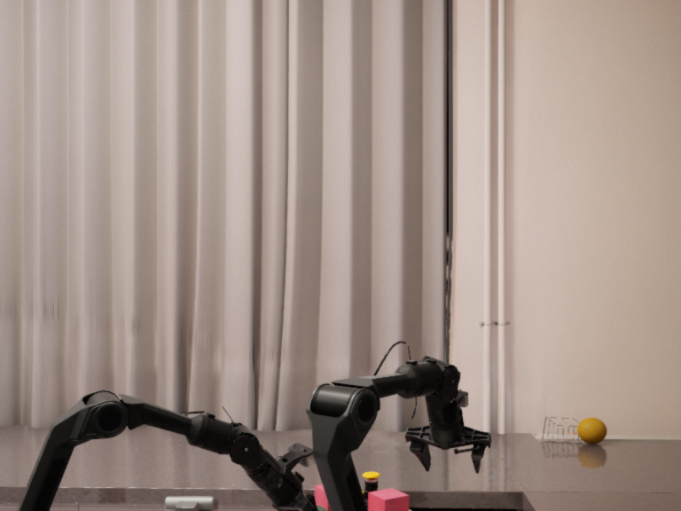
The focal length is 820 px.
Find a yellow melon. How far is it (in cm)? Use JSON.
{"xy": [590, 432], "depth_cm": 232.3}
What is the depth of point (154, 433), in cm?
249.5
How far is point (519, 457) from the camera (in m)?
2.200
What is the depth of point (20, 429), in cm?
254.5
